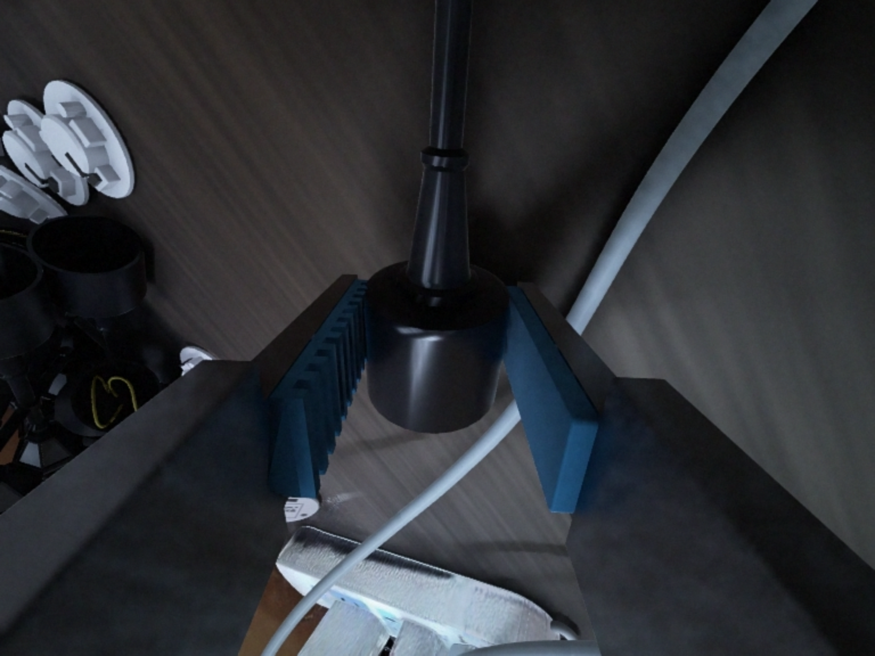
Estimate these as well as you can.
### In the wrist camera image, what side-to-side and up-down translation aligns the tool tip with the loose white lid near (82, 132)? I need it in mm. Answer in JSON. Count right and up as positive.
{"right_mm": -120, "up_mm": 42}

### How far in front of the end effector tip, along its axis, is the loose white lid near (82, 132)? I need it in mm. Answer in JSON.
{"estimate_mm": 57}

